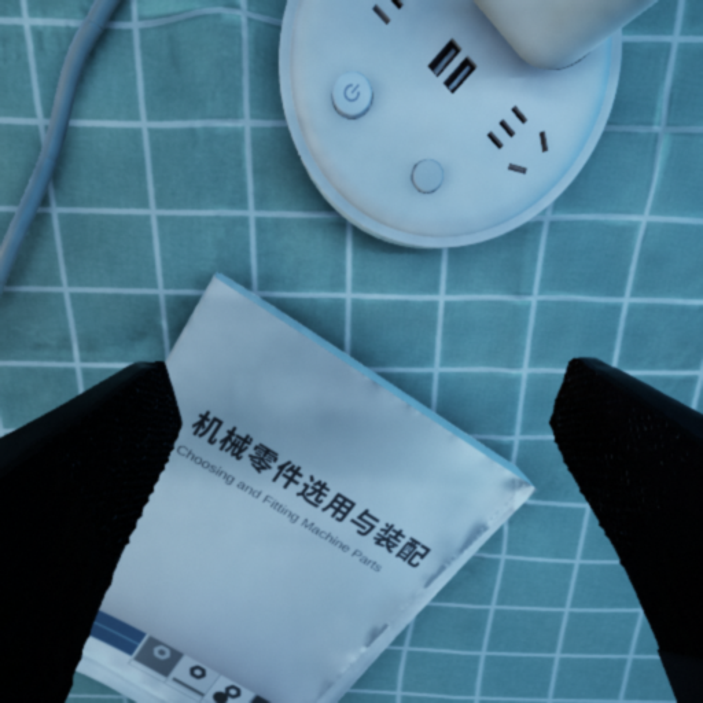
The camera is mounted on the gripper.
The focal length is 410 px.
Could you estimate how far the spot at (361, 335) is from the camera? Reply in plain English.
The range from the camera to the spot at (361, 335) is 21.3 cm.
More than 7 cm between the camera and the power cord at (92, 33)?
Yes.
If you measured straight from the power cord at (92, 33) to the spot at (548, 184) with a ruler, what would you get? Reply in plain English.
The direct distance between the power cord at (92, 33) and the spot at (548, 184) works out to 20.1 cm.
